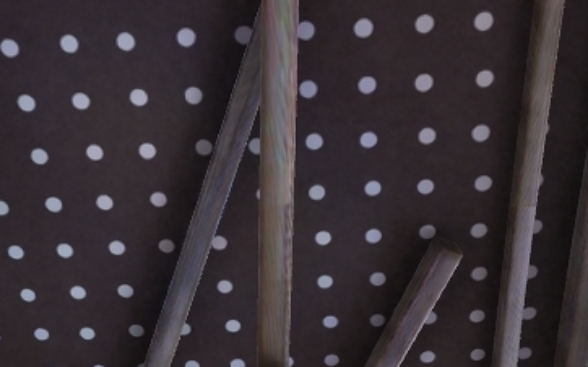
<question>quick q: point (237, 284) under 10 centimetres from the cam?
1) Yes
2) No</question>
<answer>2)</answer>
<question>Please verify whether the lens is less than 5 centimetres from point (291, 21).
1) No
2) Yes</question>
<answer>1)</answer>
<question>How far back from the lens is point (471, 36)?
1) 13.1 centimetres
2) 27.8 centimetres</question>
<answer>1)</answer>
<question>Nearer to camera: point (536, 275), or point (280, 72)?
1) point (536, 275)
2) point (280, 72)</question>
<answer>2)</answer>
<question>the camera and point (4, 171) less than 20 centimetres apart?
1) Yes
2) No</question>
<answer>1)</answer>
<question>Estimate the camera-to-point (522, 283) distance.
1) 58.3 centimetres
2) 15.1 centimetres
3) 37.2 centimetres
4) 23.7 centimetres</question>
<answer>2)</answer>
